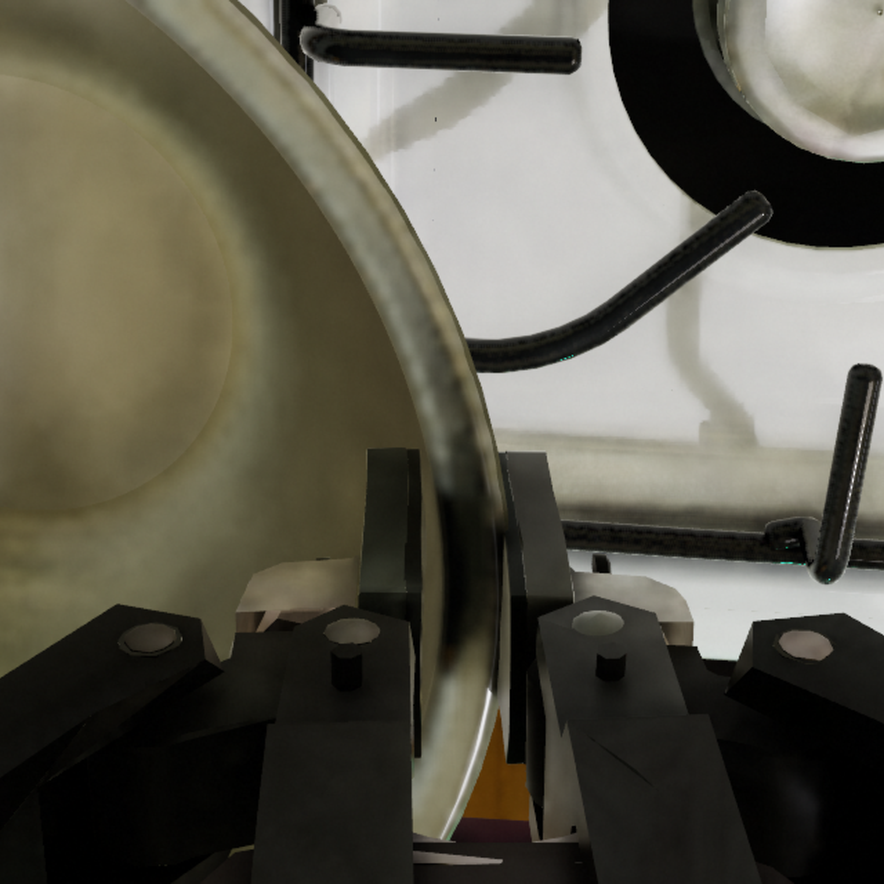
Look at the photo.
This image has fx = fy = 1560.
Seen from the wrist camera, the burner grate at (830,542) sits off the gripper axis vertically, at 6.0 centimeters down.
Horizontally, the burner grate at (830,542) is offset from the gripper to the right.
